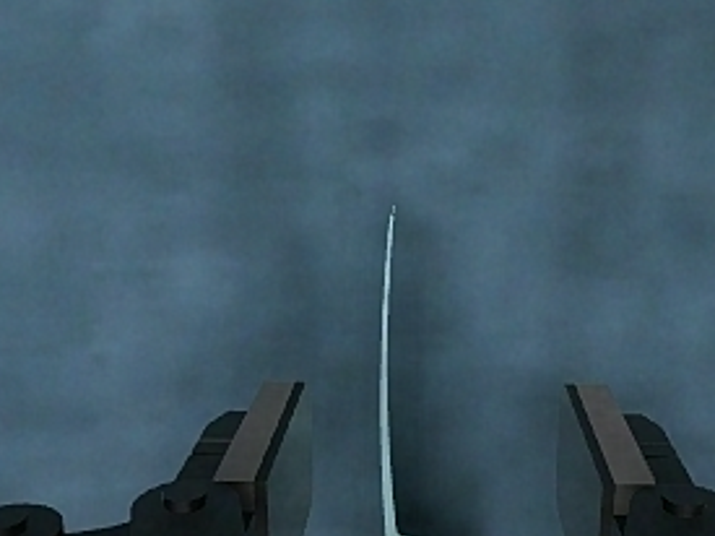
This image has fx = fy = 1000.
which of the surface at (295,433) and the surface at (622,521) does the camera see from farther away
Answer in a sentence.

Comparing the surface at (622,521) and the surface at (295,433), the more distant object is the surface at (295,433).

Which is nearer in depth, the surface at (237,516) or the surface at (295,404)? Answer in a sentence.

Between the surface at (237,516) and the surface at (295,404), the one that comes first in depth is the surface at (237,516).

the depth at the surface at (674,493)? Answer in a sentence.

The camera is separated from the surface at (674,493) by 11.0 cm.

If I'm looking through this camera, how far away is the surface at (201,532)? Tell me briefly.

The surface at (201,532) is at a depth of 10.8 cm.

How far is the surface at (596,409) from where the picture was taken? Answer in a sentence.

The camera's distance to the surface at (596,409) comes out to 14.0 cm.

In the actual world, the surface at (201,532) is how far from the surface at (596,409)? Answer in a sentence.

The real-world distance between the surface at (201,532) and the surface at (596,409) is approximately 6.1 cm.

